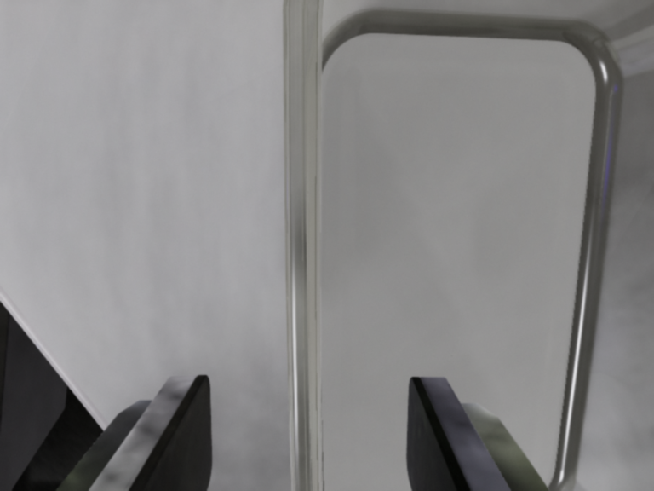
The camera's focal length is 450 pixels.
The distance from the fingertips to the spot at (154, 375) is 5.3 cm.
Distance from the claw tips to the spot at (22, 99) is estimated at 9.2 cm.
Measured from the fingertips, the spot at (73, 102) is 8.6 cm away.
